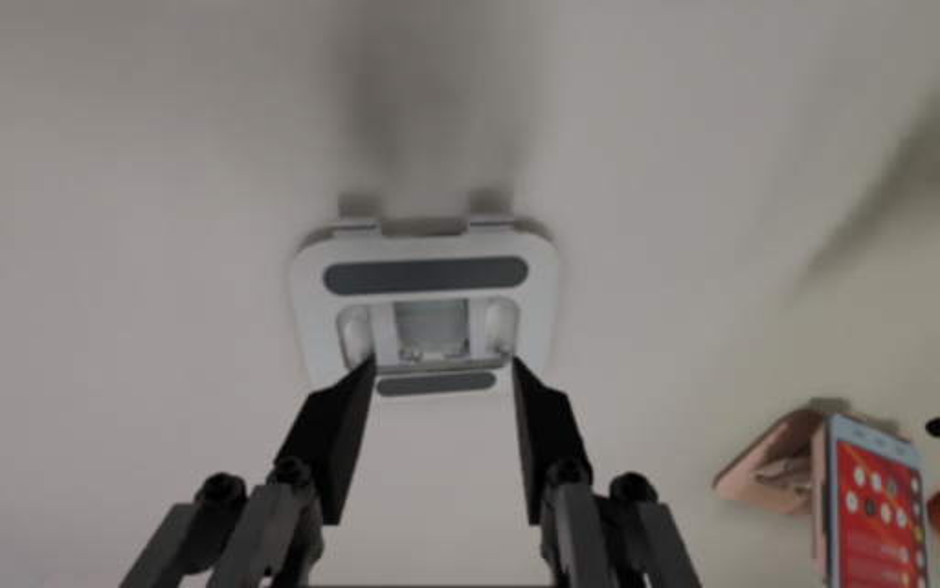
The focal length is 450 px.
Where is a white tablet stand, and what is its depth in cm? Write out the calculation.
Location: (452, 289)
Endpoints: (296, 311), (556, 304)
Span in the image = √((556 - 296)² + (311 - 304)²) = 260 px
True span ≈ 15.2 cm
Depth = focal length · true span / span in the image = 450 · 15.2 / 260 = 26.3 cm
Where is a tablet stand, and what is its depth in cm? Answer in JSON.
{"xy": [786, 486], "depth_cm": 41.0}
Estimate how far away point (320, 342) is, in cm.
26.8
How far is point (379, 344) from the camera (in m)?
0.28
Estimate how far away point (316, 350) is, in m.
0.27
